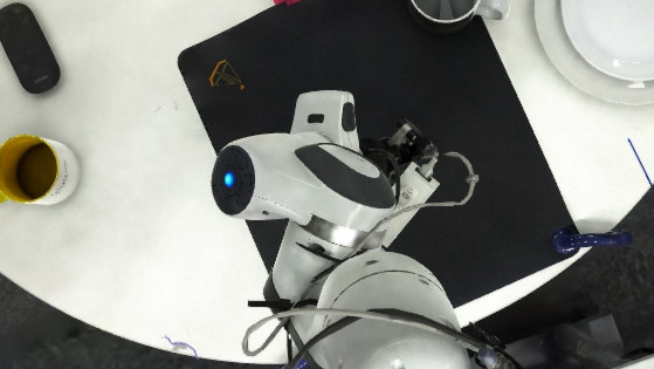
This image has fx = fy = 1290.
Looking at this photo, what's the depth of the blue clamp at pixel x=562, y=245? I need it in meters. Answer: approx. 1.57 m
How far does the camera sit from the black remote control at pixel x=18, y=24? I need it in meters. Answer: approx. 1.64 m
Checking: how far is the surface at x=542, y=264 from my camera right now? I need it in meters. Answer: approx. 1.59 m
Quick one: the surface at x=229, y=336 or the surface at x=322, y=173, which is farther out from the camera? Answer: the surface at x=229, y=336
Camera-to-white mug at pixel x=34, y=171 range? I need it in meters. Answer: approx. 1.63 m
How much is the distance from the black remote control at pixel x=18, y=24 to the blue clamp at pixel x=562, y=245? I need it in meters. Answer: approx. 0.73 m
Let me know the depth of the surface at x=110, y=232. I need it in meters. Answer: approx. 1.63 m
